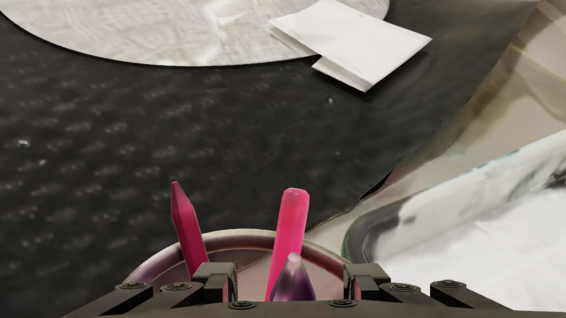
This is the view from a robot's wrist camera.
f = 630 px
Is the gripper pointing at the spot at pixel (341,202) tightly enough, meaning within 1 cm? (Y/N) N.
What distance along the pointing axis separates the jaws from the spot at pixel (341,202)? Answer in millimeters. 201
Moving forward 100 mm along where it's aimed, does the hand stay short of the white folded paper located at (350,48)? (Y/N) Y.
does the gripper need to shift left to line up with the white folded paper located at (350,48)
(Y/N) N.
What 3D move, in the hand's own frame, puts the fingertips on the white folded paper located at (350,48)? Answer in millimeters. right: 47, up: 103, forward: 300
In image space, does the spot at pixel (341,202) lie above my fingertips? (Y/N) Y.
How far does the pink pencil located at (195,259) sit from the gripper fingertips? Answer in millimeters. 41
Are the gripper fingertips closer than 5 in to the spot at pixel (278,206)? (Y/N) N.
